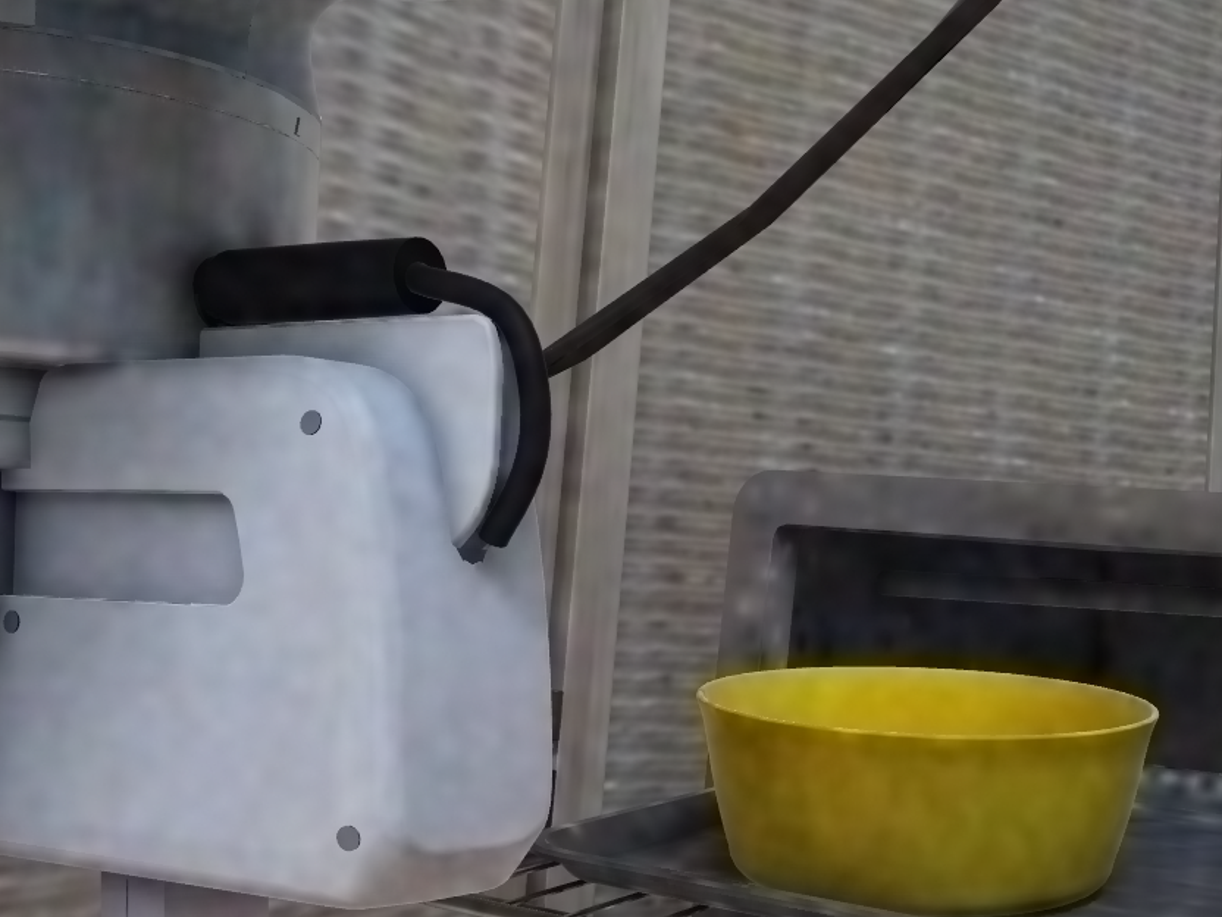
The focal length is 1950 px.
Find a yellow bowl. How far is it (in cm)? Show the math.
Position in the image: (830, 761)
Edge pixels: (715, 792), (1136, 792)
Span in pixels = 1136 - 715 = 421 px
Real span ≈ 10.5 cm
Distance from the camera = focal length × real span / span in pixels = 1950 × 10.5 / 421 = 48.6 cm
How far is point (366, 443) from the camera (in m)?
0.257
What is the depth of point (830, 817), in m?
0.462
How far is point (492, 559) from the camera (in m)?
0.271
